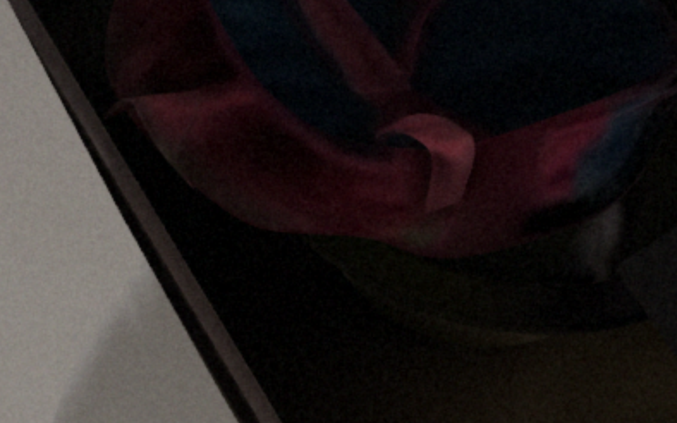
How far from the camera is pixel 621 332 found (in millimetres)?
1411

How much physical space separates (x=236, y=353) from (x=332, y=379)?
0.959m

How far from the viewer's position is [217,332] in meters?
0.450

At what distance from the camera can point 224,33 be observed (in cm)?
85.8

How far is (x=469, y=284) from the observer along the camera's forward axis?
0.972 metres

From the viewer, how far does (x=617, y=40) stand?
880 mm

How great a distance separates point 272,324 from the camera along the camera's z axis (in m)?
1.416

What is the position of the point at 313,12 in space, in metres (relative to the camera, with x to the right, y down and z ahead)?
(-0.013, -0.104, 0.886)

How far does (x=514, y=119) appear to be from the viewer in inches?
33.21

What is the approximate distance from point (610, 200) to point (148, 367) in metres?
0.459

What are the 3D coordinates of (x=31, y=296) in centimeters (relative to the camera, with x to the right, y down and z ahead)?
(-8.1, 2.2, 45.3)

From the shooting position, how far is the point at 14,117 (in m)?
0.465

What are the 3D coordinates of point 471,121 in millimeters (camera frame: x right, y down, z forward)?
(67, -45, 843)

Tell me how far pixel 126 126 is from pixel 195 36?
603mm

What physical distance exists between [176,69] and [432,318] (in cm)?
44.6

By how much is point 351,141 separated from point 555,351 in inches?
25.04

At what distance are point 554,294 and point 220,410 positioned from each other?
0.549 metres

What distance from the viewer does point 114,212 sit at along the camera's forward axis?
45.7 centimetres
